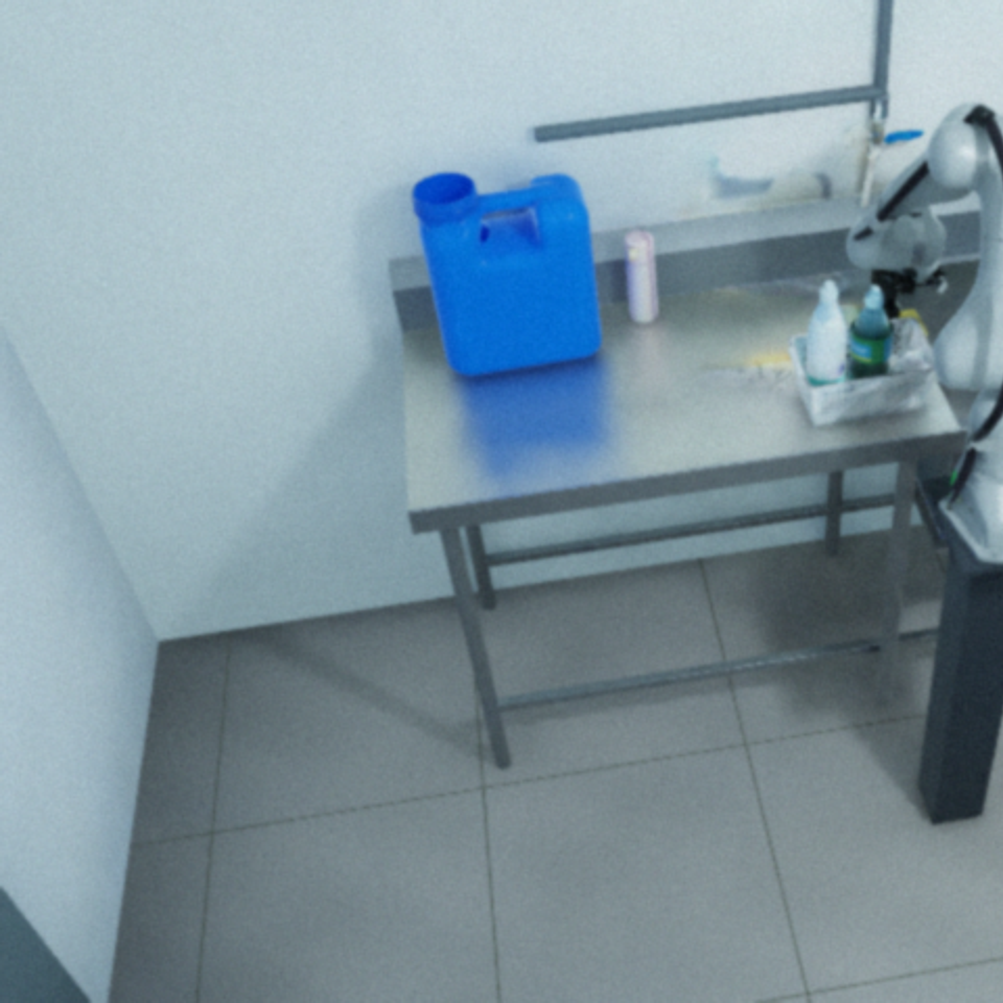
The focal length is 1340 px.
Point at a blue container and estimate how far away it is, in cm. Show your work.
Position in the image: (529, 301)
Endpoints: (498, 192), (526, 367)
Apparent size = √((526 − 498)² + (367 − 192)²) = 177 px
True size ≈ 36.9 cm
Distance from the camera = focal length × true size ÷ apparent size = 1340 × 36.9 ÷ 177 = 279.4 cm
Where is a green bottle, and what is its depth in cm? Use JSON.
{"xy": [868, 324], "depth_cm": 249.4}
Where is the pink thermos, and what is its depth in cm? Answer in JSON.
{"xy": [646, 293], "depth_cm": 282.2}
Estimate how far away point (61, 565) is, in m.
2.901
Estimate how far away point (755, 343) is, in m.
2.808
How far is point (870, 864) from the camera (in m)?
2.933
